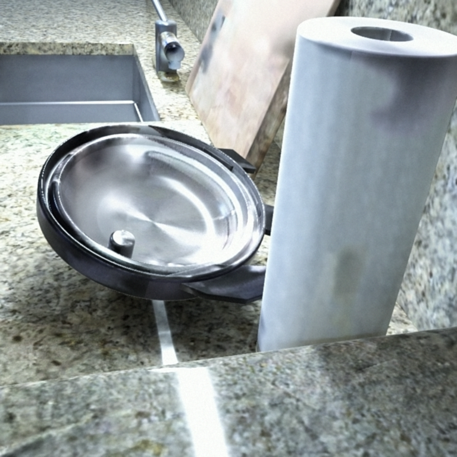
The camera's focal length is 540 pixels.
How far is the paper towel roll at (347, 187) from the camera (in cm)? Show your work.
True span ≈ 10.2 cm
Opposite edges: (278, 179), (426, 198)
Span in the image = √((426 − 278)² + (198 − 179)²) = 149 px
Depth = focal length × true span ÷ span in the image = 540 × 10.2 ÷ 149 = 37.0 cm
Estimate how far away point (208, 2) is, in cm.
133.2
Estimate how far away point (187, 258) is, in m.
0.547
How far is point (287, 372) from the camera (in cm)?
32.0
